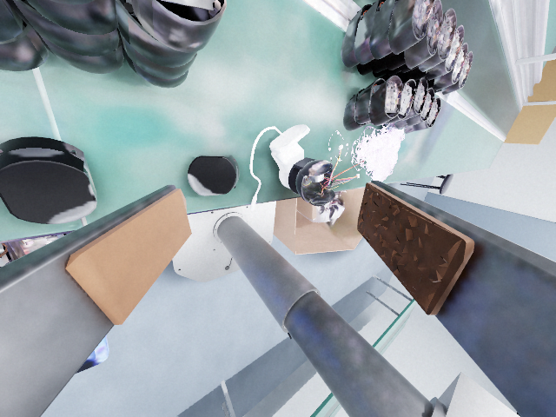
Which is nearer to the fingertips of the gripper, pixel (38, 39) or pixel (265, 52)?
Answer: pixel (38, 39)
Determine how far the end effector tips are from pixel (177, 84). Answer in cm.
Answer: 26.4
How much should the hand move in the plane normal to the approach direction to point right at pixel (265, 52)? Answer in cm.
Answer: left 1.2, then up 15.0
